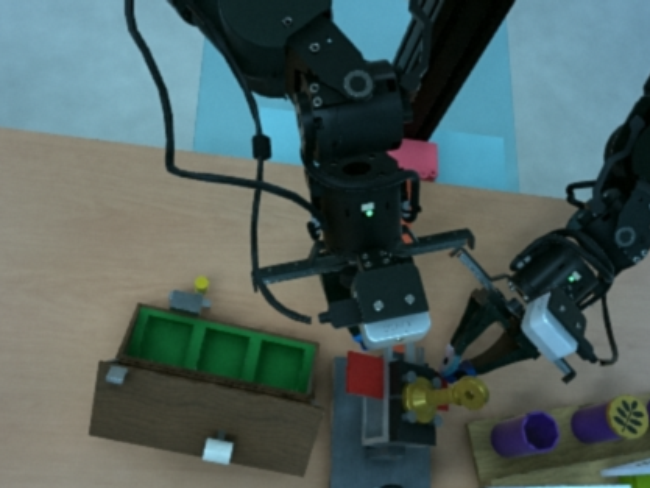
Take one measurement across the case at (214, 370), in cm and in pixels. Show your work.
Actual span ≈ 17.8 cm
Edge pixels: (118, 350), (314, 391)
Apparent span = √((314 − 118)² + (391 − 350)²) = 200 px
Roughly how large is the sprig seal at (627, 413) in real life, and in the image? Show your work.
Actual span ≈ 4.1 cm
Edge pixels: (627, 394), (627, 439)
Apparent span = 439 − 394 = 45 px
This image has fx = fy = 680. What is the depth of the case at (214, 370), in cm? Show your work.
Distance from the camera = focal length × actual span ÷ apparent span = 680 × 17.8 ÷ 200 = 60.5 cm
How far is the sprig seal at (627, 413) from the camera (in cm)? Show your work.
Distance from the camera = focal length × actual span ÷ apparent span = 680 × 4.1 ÷ 45 = 62.0 cm
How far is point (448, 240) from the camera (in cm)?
50.0
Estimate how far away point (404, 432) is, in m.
0.57
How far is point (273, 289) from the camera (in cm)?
68.5
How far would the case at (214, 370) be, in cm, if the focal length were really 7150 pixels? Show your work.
Distance from the camera = focal length × actual span ÷ apparent span = 7150 × 17.8 ÷ 200 = 636.4 cm
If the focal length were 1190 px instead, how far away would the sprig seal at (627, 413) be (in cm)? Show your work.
Distance from the camera = focal length × actual span ÷ apparent span = 1190 × 4.1 ÷ 45 = 108.4 cm
